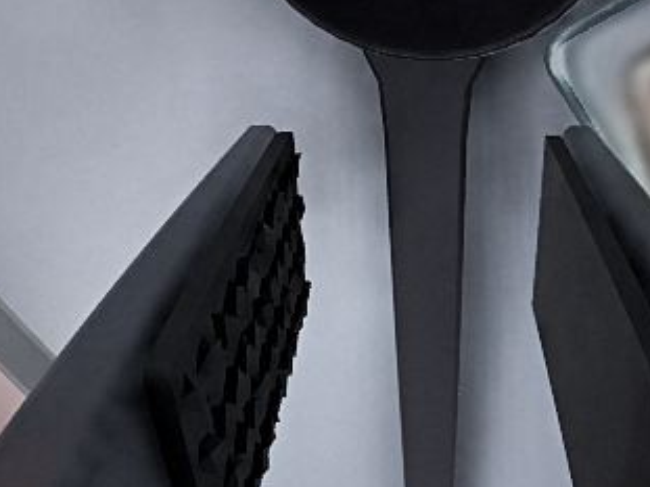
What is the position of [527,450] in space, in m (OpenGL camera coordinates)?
(0.038, -0.039, -0.129)

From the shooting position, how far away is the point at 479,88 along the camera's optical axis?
0.096 m

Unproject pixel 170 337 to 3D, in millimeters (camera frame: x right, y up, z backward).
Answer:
(-11, -6, -49)

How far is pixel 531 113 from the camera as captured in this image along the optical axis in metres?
0.096

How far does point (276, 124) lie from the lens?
107 millimetres

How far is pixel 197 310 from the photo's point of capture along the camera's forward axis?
2.04 inches

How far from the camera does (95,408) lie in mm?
41

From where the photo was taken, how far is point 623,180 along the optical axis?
0.221 feet

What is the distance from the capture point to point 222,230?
6.4cm

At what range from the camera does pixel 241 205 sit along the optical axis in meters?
0.068

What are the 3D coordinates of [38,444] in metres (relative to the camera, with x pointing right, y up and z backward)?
(-0.016, -0.011, -0.038)

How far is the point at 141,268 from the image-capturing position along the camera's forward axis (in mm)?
57
